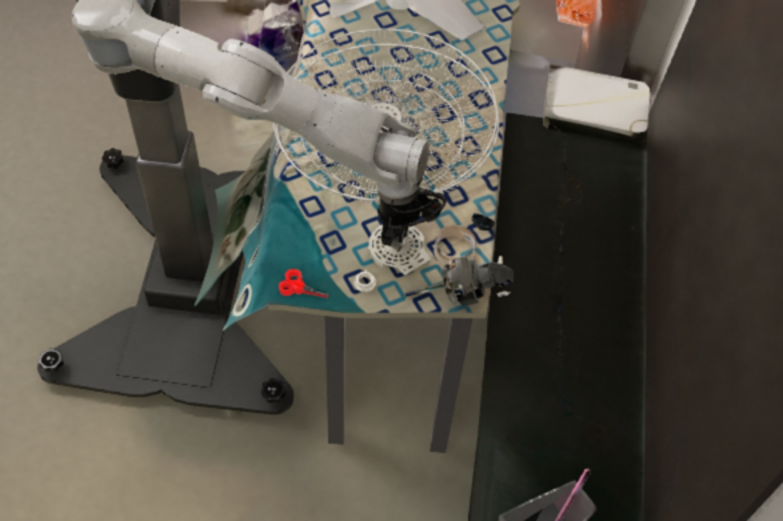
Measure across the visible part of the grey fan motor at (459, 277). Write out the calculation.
True size ≈ 9.0 cm
Edges: (459, 257), (459, 305)
Size in the image = 305 - 257 = 48 px
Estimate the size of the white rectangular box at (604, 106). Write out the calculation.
True size ≈ 23.0 cm
Edges: (545, 95), (647, 114)
Size in the image = √((647 - 545)² + (114 - 95)²) = 104 px
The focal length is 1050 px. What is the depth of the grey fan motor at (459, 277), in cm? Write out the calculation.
Distance = focal length · true size / size in the image = 1050 · 9.0 / 48 = 196.9 cm
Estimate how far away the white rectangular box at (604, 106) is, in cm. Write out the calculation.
Distance = focal length · true size / size in the image = 1050 · 23.0 / 104 = 232.2 cm
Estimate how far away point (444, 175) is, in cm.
220.3
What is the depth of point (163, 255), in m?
2.759
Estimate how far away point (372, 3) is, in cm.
249.2
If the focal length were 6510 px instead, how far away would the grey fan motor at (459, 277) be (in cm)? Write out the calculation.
Distance = focal length · true size / size in the image = 6510 · 9.0 / 48 = 1220.6 cm
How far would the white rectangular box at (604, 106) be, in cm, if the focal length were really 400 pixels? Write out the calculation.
Distance = focal length · true size / size in the image = 400 · 23.0 / 104 = 88.5 cm
